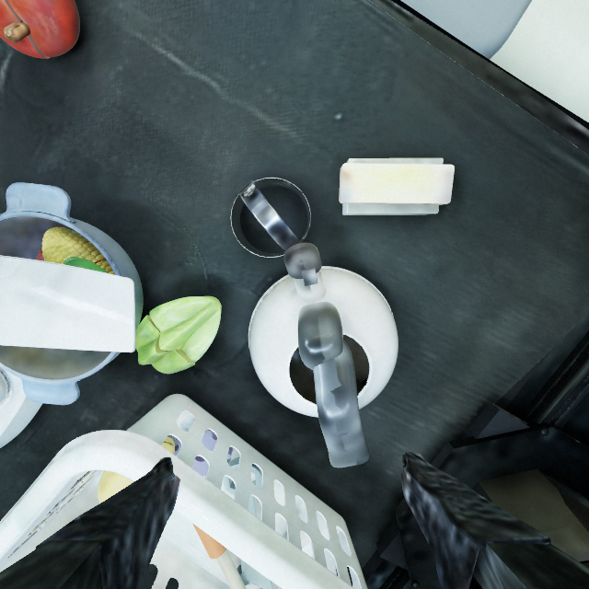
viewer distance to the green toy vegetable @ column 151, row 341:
23.4 centimeters
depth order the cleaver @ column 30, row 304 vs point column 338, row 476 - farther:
Point column 338, row 476
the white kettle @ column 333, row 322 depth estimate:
14.5 centimeters
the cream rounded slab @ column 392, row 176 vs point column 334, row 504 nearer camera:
The cream rounded slab @ column 392, row 176
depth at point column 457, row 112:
22.9 centimeters
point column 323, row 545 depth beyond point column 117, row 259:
3.3 centimeters
